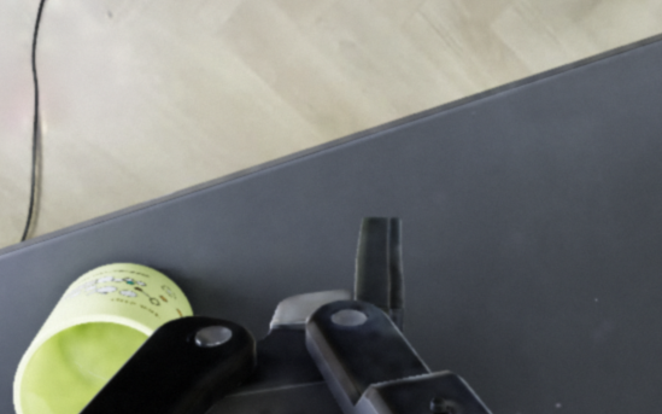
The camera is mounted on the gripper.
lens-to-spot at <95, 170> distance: 1.3 m
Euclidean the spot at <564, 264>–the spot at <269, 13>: 0.8 m
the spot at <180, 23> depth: 1.2 m
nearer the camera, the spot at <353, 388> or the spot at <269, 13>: The spot at <353, 388>
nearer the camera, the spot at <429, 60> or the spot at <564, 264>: The spot at <564, 264>
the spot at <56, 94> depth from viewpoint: 1.2 m
